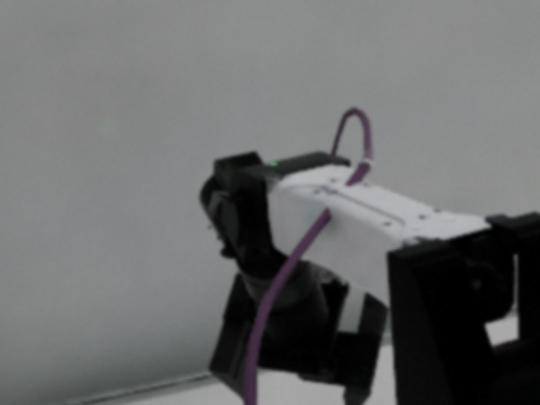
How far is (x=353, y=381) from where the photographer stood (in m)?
0.767

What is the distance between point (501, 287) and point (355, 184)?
0.492 feet

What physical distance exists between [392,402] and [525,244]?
586 mm

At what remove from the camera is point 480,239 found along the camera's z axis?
48.9cm

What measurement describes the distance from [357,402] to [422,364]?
1.104 feet

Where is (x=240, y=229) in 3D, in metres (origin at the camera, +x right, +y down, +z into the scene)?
(-0.021, 0.020, 0.658)

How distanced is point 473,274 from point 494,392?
0.059m

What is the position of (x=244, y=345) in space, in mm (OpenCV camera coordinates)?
(-23, 132, 835)

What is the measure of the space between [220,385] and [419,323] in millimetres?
645

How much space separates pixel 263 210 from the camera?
25.26 inches

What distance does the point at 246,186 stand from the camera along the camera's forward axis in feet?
2.168

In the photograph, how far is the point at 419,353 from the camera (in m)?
0.463

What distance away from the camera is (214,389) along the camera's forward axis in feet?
3.482

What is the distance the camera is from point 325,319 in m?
0.783

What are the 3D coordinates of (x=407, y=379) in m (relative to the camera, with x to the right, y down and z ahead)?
(0.072, 0.092, 0.479)

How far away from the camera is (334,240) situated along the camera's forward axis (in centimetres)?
57.4

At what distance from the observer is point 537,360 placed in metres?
0.474

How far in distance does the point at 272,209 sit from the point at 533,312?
0.645ft
